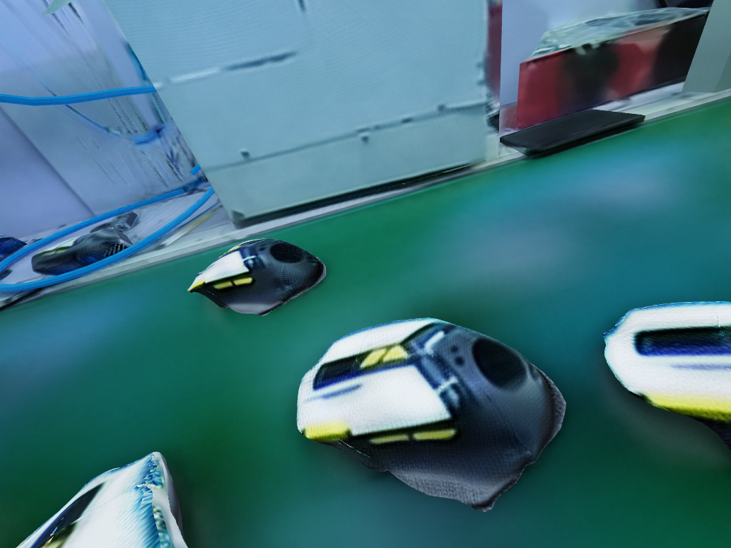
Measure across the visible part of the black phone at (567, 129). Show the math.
True size ≈ 16.3 cm
Opposite edges: (510, 147), (624, 112)
Size in the image = √((624 - 510)² + (147 - 112)²) = 119 px
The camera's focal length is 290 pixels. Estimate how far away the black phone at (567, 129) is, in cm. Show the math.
Depth = focal length · true size / size in the image = 290 · 16.3 / 119 = 39.7 cm
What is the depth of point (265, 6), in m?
0.256
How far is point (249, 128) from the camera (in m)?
0.306
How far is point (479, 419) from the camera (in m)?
0.114
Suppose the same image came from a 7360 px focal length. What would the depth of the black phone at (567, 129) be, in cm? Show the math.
Depth = focal length · true size / size in the image = 7360 · 16.3 / 119 = 1008.1 cm
